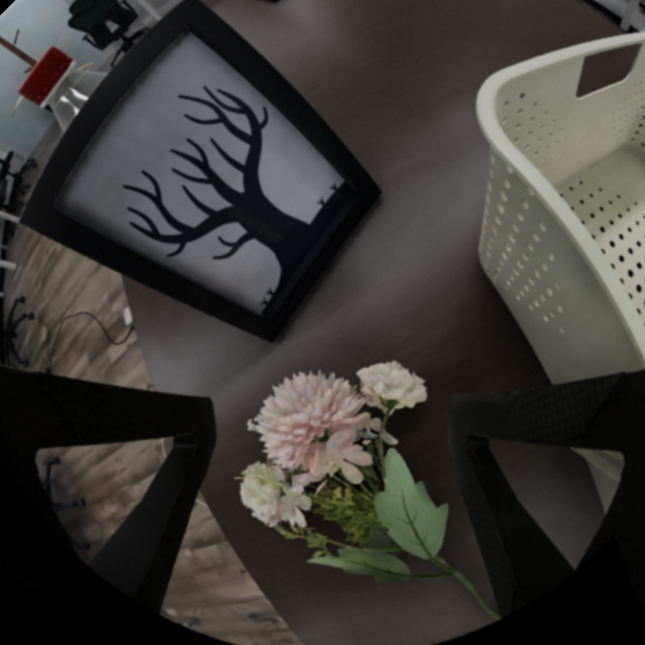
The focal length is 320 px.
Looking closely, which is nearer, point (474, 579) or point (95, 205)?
point (95, 205)

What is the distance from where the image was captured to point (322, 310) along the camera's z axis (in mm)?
253

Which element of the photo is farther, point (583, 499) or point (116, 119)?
point (583, 499)

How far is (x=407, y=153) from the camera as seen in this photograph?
24.8cm

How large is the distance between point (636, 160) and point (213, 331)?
1.460ft

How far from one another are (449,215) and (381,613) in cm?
35.0

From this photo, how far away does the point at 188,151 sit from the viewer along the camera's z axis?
0.157 meters

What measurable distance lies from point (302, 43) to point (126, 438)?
48.3 cm

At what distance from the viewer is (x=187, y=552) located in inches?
44.03

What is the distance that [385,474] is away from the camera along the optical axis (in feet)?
0.599

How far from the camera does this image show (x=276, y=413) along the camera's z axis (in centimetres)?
15.8

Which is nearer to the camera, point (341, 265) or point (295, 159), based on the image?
point (295, 159)

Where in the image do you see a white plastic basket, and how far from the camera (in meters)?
[527, 217], 0.104 meters

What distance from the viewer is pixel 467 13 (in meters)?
0.248

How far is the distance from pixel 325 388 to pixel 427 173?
0.198m

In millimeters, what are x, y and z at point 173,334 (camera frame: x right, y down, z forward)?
(-153, 11, 303)

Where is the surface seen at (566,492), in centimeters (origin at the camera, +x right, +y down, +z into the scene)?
(18.8, 13.0, 16.9)

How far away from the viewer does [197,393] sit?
0.930 ft
